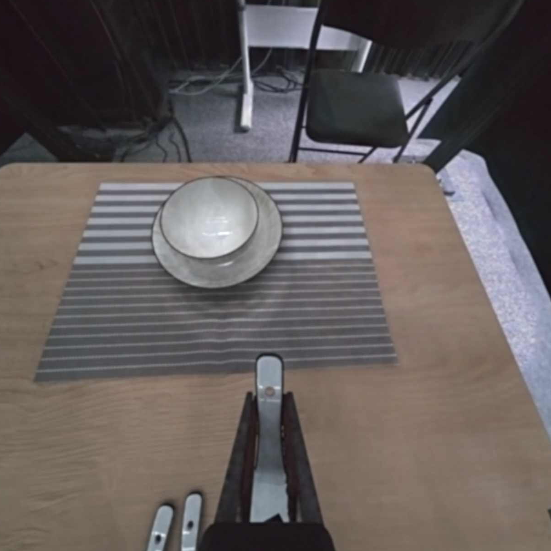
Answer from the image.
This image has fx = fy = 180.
Find the gripper displacement, left-right and up-down in the camera view, that aligns it with the white bowl @ (211, 227). Report lengths in inches.
left: 3.4 in and up: 5.7 in
Find the distance between the white soup spoon @ (163, 529) and the camera. Report lengths in inches.
6.9 in
To line the hand up with the white soup spoon @ (163, 529), how far left or right, and how far up or down? Report lengths in inches.
left: 4.0 in and down: 6.3 in
15 in forward along the gripper axis — would that still leave it short of the white bowl @ (211, 227)?
no
